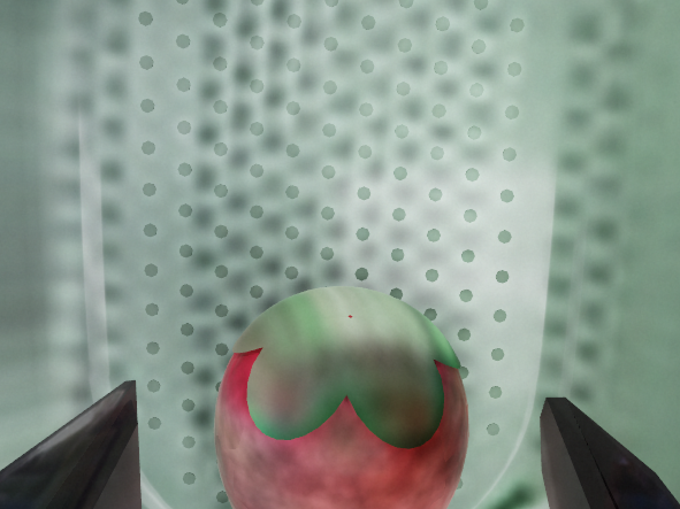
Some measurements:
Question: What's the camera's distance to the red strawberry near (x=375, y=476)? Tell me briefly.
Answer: Estimated at 0.139 meters.

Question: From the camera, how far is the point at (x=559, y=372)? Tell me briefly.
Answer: 0.185 meters from the camera.

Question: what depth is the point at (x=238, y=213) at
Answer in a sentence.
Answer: The depth is 0.179 meters.

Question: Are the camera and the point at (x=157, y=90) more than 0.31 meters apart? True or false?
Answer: False.

